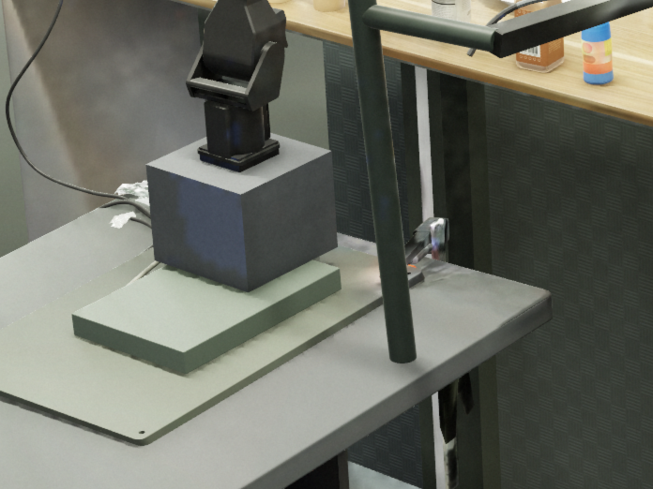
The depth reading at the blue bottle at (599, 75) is 11.3 feet.
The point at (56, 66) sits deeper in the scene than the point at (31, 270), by 2.1 feet.
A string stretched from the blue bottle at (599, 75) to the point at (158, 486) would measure 2.5 feet.
